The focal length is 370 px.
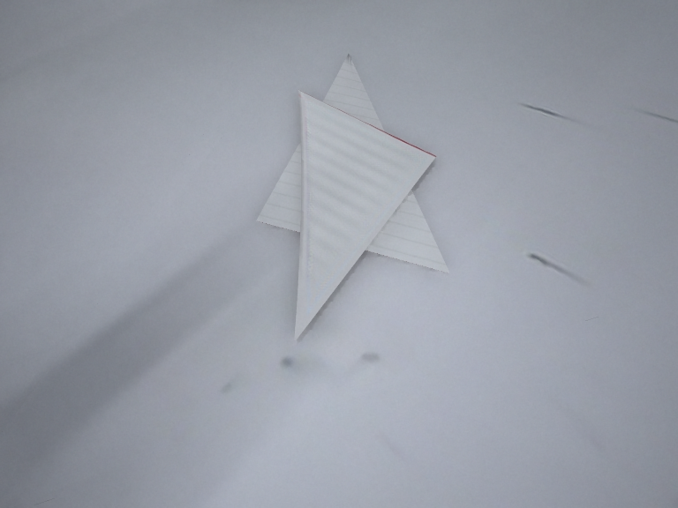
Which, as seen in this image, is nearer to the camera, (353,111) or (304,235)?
(304,235)

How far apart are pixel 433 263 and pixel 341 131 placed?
0.086m

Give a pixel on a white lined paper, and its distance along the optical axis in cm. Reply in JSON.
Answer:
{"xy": [418, 242], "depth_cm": 16.1}

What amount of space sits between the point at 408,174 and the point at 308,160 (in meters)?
0.049

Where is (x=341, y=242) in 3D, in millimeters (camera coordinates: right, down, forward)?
(1, -5, 159)

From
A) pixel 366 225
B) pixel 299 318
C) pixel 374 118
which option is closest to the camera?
pixel 299 318

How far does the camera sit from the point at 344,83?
0.215 metres

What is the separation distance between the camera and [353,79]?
0.217m

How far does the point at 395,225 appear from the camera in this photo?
0.165 meters

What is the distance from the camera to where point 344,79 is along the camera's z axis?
21.6cm

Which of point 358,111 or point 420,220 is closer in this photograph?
point 420,220

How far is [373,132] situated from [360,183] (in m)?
0.034

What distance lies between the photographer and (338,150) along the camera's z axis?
0.186 meters

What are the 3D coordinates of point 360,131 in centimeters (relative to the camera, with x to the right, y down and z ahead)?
(1.1, -6.4, 19.2)

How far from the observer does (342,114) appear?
0.652ft

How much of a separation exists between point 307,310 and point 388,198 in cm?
6.5

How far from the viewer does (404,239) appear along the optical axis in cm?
16.2

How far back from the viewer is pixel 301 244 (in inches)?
6.26
